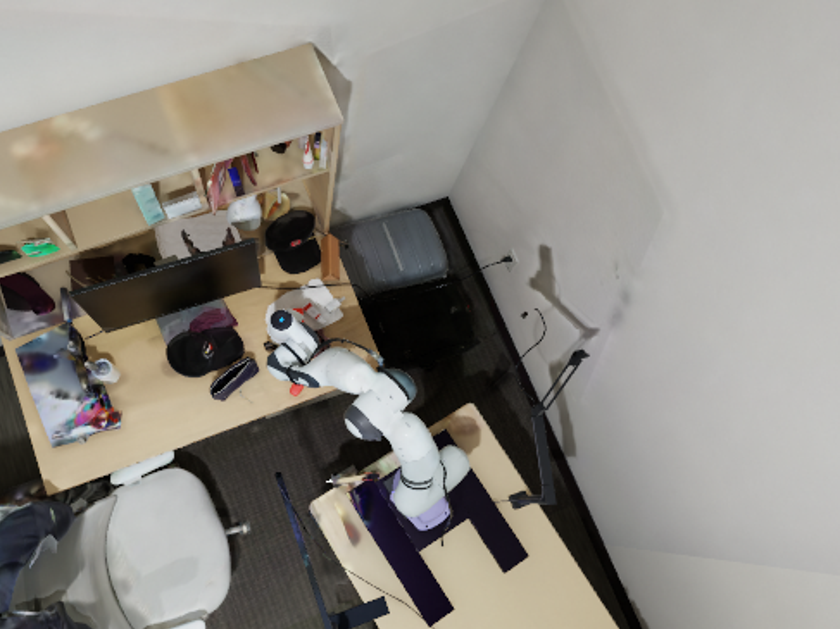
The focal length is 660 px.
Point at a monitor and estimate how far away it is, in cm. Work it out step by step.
Pixel: (214, 276)
Edges: (98, 324), (259, 270)
Size in pixels = √((259 − 98)² + (324 − 270)²) = 170 px
True size ≈ 53.1 cm
Depth = focal length × true size / size in pixels = 660 × 53.1 / 170 = 206.2 cm
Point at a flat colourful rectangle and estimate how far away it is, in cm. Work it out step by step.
Pixel: (75, 386)
Edges: (45, 332), (89, 435)
Size in pixels = √((89 − 45)² + (435 − 332)²) = 112 px
True size ≈ 40.1 cm
Depth = focal length × true size / size in pixels = 660 × 40.1 / 112 = 236.3 cm
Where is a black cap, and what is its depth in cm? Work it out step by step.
Pixel: (292, 247)
Edges: (287, 213), (297, 273)
Size in pixels = √((297 − 287)² + (273 − 213)²) = 61 px
True size ≈ 21.9 cm
Depth = focal length × true size / size in pixels = 660 × 21.9 / 61 = 237.0 cm
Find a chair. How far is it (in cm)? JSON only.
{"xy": [137, 562], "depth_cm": 241.6}
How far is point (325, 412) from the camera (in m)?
3.080
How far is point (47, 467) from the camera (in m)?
2.199
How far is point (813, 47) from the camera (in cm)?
126.0
